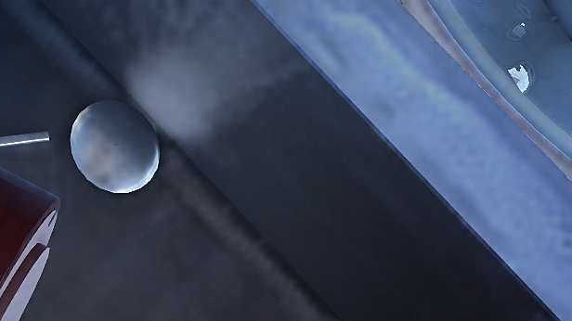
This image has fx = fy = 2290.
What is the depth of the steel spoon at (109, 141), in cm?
67.8
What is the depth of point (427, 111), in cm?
49.9
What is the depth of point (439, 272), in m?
0.544
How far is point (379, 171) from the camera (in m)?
0.521
